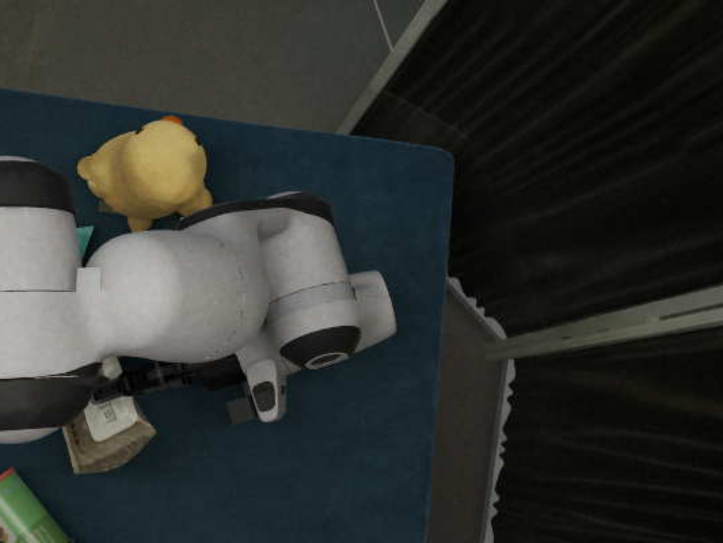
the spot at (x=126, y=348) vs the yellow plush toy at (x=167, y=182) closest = The spot at (x=126, y=348)
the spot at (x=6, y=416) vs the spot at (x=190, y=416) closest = The spot at (x=6, y=416)
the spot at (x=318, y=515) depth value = 1.51 m
